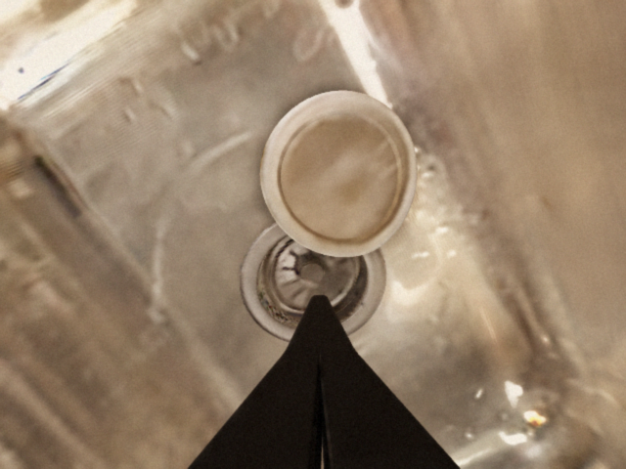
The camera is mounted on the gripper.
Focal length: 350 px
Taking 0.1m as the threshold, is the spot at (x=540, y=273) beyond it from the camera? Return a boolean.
true

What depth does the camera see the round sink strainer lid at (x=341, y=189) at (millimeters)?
The round sink strainer lid at (x=341, y=189) sits about 211mm away.

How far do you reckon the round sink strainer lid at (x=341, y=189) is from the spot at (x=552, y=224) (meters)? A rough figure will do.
It comes to 0.12m.

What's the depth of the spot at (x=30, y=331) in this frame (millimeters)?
Depth: 186mm.

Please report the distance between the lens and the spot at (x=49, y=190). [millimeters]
Roughly 200mm from the viewpoint.

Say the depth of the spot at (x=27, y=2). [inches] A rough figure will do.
It's about 6in away.

